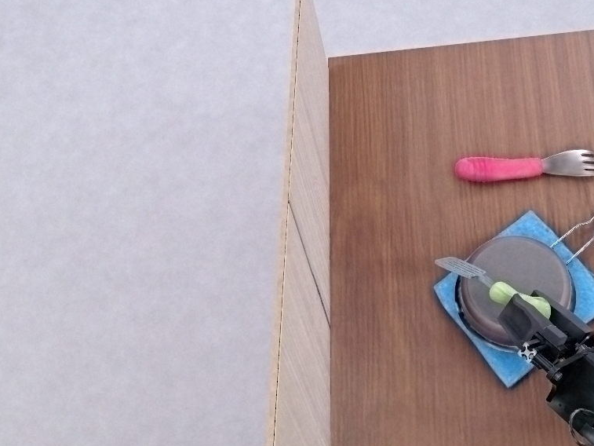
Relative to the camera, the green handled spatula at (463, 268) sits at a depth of 683 millimeters.
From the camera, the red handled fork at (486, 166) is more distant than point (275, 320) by 204 millimeters.
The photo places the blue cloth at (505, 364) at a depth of 730 millimeters.
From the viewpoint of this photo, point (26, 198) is 1755 millimeters away.
